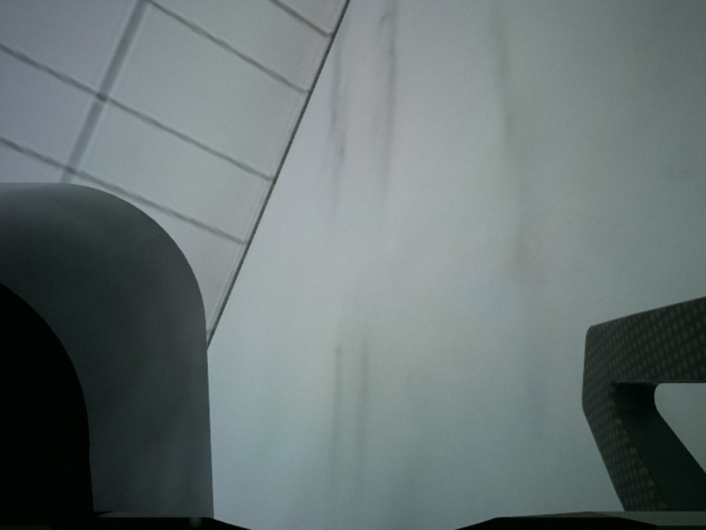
<question>In which lateral direction, left or right, does the spot at pixel (523, 64) sit relative to the gripper?</question>
<answer>Right.</answer>
<question>What advance is still needed to bring the fingertips level with the spot at pixel (624, 208)? I need it in meters.</question>
<answer>0.158m.</answer>
<question>How far forward until the jaws are level with the spot at pixel (285, 276)? I need it in meters.</question>
<answer>0.344m.</answer>
<question>Do you need to move left to be aligned with the spot at pixel (624, 208)?</question>
<answer>No.</answer>
<question>How far sideways must you move the gripper to be aligned with the spot at pixel (285, 276)? I need it in meters.</question>
<answer>Left: 0.037m.</answer>
<question>In image space from the wrist cam, does the gripper go up or down toward the spot at pixel (523, 64)?</question>
<answer>Up.</answer>
<question>Along the approach direction, how far must the gripper still advance to reach the spot at pixel (523, 64)? I need it in meters.</question>
<answer>0.247m.</answer>
